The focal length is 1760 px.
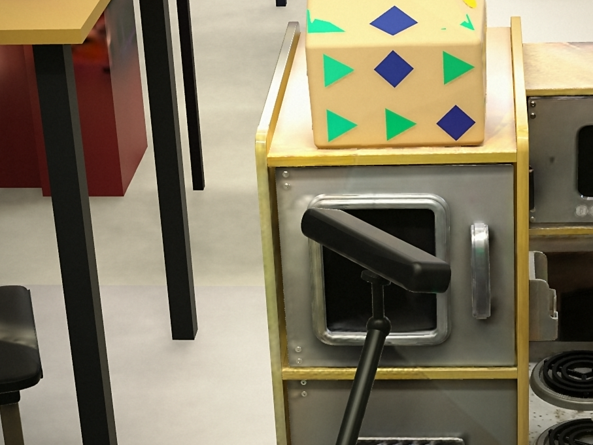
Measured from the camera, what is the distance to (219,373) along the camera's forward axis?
341.8 centimetres

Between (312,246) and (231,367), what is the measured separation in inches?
63.14

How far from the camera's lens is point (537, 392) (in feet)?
7.243

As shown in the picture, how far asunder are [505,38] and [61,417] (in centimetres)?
150.2

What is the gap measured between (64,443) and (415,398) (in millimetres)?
1410

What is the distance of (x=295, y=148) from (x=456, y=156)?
0.556ft

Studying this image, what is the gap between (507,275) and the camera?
6.117 ft

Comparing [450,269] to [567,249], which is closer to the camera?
[450,269]

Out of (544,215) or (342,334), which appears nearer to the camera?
(342,334)

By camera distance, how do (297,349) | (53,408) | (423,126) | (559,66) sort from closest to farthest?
(423,126), (297,349), (559,66), (53,408)

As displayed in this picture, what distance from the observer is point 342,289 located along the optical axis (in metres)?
1.891

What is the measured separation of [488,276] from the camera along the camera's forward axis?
6.021 ft

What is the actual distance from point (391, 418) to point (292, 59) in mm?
444

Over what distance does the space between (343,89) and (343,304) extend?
0.245m

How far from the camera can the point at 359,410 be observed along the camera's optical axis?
147.7 centimetres

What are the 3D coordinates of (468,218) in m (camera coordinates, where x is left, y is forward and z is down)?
(-0.180, 1.840, -0.004)

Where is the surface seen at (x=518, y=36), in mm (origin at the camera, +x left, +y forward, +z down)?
(-261, 2058, -218)

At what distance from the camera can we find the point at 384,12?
1.788 meters

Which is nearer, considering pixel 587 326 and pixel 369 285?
pixel 369 285

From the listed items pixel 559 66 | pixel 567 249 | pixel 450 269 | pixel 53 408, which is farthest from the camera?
pixel 53 408

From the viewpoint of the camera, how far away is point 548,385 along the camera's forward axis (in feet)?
7.253

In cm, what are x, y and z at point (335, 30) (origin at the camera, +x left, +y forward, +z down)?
(-3.9, 178.8, -19.5)

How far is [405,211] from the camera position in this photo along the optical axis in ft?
6.048
